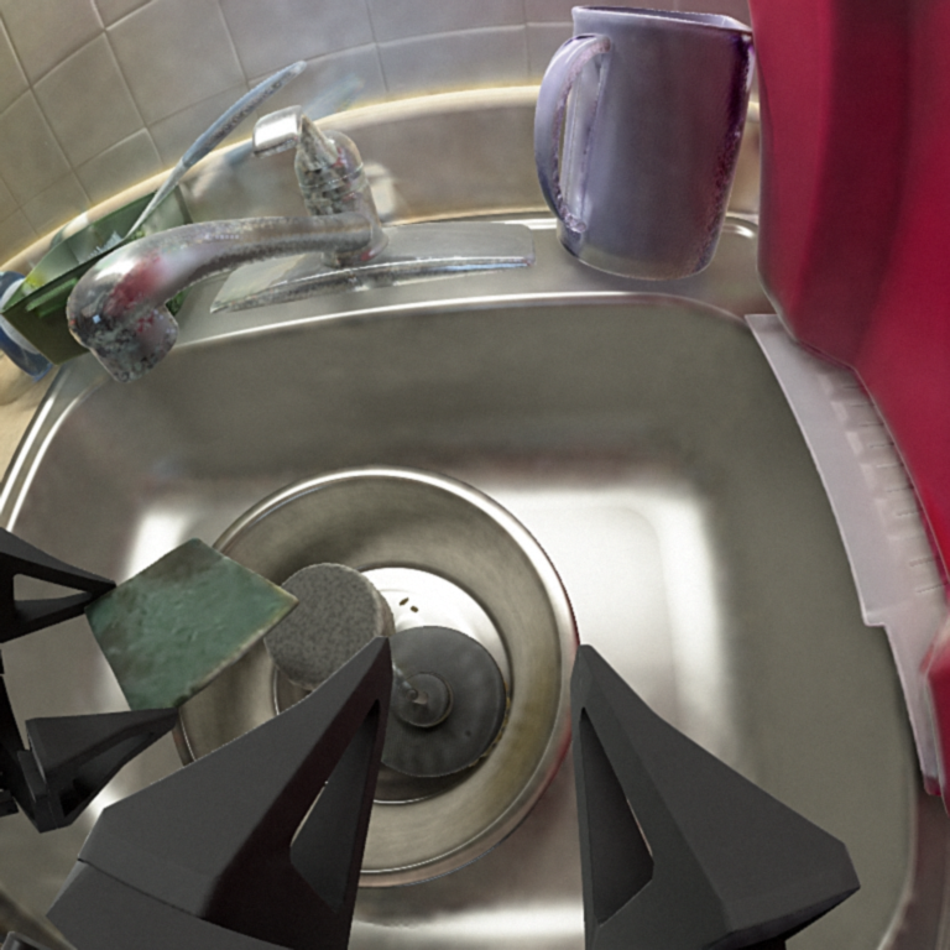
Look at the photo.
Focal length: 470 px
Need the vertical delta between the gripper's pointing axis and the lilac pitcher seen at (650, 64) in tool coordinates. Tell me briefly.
A correction of 19.3 cm up.
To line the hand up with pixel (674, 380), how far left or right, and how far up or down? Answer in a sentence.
Correction is 12.6 cm right and 2.0 cm up.
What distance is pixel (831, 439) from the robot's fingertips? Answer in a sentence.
I estimate 19.0 cm.
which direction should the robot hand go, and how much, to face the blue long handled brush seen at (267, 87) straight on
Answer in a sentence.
The offset is 15.0 cm left and 23.0 cm up.
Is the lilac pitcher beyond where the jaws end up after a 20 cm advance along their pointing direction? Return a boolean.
False
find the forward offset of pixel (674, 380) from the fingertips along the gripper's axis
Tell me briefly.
Still 23.2 cm.
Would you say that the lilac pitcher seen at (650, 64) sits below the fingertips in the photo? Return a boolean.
False.
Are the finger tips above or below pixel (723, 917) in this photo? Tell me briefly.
In the photo, the finger tips are above pixel (723, 917).
